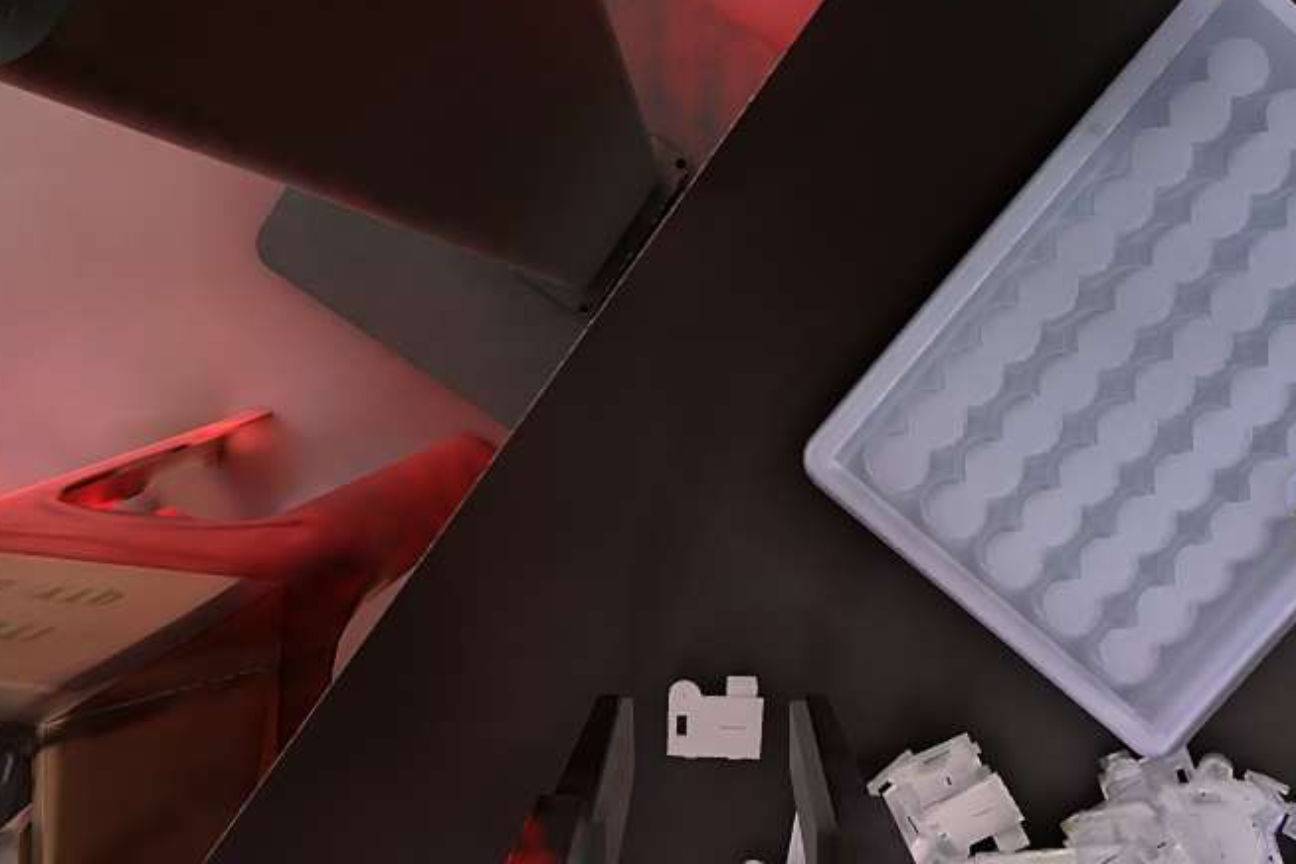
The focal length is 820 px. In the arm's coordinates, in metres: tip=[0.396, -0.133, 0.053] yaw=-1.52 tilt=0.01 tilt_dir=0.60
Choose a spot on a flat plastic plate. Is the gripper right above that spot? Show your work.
Flat plastic plate: pixel (719, 716)
Spot straight below the gripper: (712, 707)
Offset right in the image ≈ 0.002 m
Offset up in the image ≈ -0.002 m
Image right, in the arm's axes = (cos(yaw), sin(yaw)) = (cos(-1.52), sin(-1.52)) = (0.051, -0.999)
Image up, in the arm's axes = (-sin(yaw), cos(yaw)) = (0.999, 0.051)
Move = offset right × image right + offset up × image up = 0.002 × (0.051, -0.999) + (-0.002) × (0.999, 0.051) = (-0.002, -0.002) m
Goal = tip + move = (0.396, -0.133) + (-0.002, -0.002) = (0.394, -0.135) m
Length of the move = √((-0.002)² + (-0.002)²) = 0.003 m
Lined up (within 0.02 m)? 0.003 < 0.02, so yes
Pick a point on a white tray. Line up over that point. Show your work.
White tray: pixel (1172, 378)
Spot straight below the gripper: (712, 707)
Offset right in the image ≈ 0.093 m
Offset up in the image ≈ 0.069 m
Image right, in the arm's axes = (cos(yaw), sin(yaw)) = (cos(-1.52), sin(-1.52)) = (0.051, -0.999)
Image up, in the arm's axes = (-sin(yaw), cos(yaw)) = (0.999, 0.051)
Move = offset right × image right + offset up × image up = 0.093 × (0.051, -0.999) + 0.069 × (0.999, 0.051) = (0.074, -0.089) m
Goal = tip + move = (0.396, -0.133) + (0.074, -0.089) = (0.470, -0.222) m
Length of the move = √(0.074² + (-0.089)²) = 0.116 m
Already lined up (within 0.02 m)? 0.116 ≥ 0.02, so no
